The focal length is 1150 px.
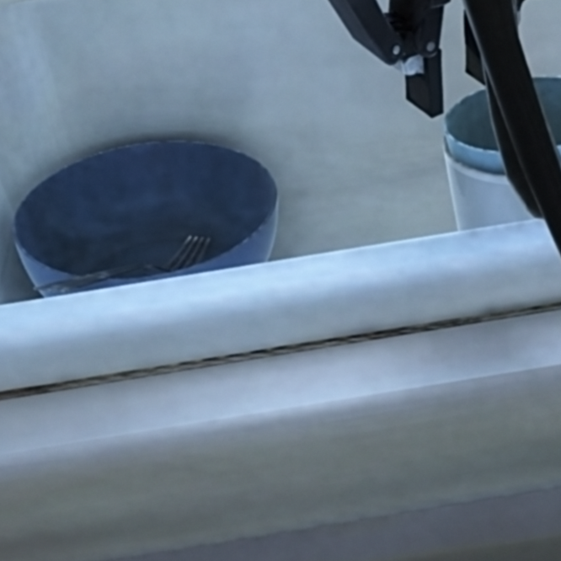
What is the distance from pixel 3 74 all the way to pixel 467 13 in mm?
663

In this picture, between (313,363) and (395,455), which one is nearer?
(395,455)

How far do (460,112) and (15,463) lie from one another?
33.6 cm

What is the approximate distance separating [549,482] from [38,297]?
0.46 m

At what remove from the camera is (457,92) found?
0.82m

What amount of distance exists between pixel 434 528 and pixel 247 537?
3.79 inches

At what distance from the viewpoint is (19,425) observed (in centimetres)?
38.1

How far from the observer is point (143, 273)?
783 mm

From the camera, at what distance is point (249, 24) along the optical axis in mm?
778

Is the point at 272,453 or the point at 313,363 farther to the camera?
the point at 313,363

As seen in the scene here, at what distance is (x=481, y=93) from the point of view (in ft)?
2.02

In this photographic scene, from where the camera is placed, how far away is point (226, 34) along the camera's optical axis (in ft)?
2.56

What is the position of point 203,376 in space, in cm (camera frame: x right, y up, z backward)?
(-2.6, -3.2, -39.0)

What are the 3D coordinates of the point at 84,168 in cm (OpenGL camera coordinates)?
(-13.6, 7.7, -79.7)

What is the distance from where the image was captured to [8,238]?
760 mm

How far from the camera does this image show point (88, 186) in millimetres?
803

